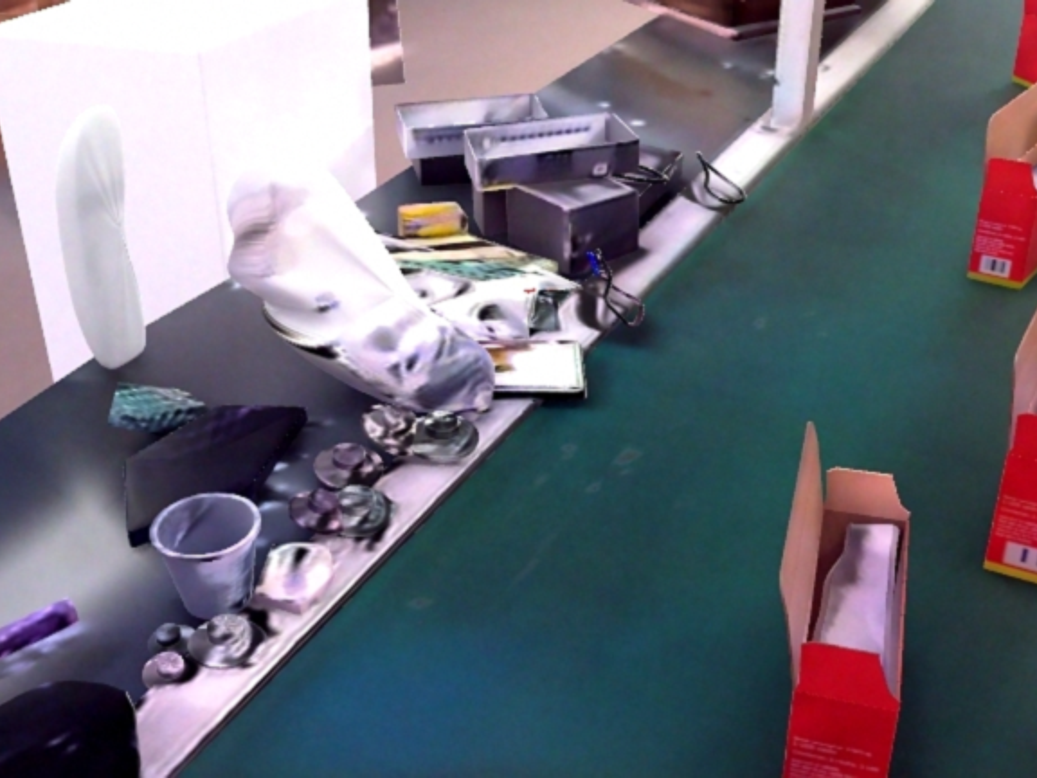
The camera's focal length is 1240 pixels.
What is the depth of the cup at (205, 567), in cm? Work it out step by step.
True span ≈ 7.7 cm
Edge pixels: (205, 493), (205, 619)
Span in the image = 619 - 493 = 126 px
Distance = focal length × true span / span in the image = 1240 × 7.7 / 126 = 75.8 cm
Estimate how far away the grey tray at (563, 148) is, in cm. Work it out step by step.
True span ≈ 16.4 cm
Edge pixels: (464, 161), (638, 140)
Span in the image = √((638 - 464)² + (161 - 140)²) = 175 px
Distance = focal length × true span / span in the image = 1240 × 16.4 / 175 = 116.2 cm
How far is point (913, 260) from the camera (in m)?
1.113
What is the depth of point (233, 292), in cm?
116.7
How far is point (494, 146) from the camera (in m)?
1.241
